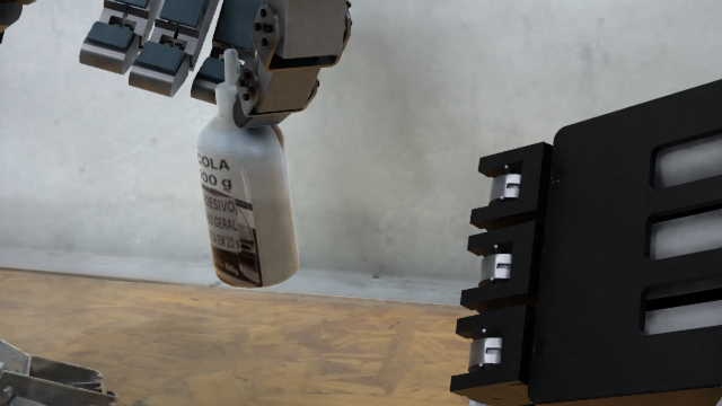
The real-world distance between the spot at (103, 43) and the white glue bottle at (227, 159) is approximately 9.3 centimetres.
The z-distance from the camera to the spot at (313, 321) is 78.6 centimetres.
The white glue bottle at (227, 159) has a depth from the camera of 66.2 centimetres.
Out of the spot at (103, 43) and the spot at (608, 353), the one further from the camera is the spot at (103, 43).
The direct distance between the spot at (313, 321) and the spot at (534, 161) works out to 38.1 centimetres.
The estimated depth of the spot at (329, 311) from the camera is 80.4 centimetres.
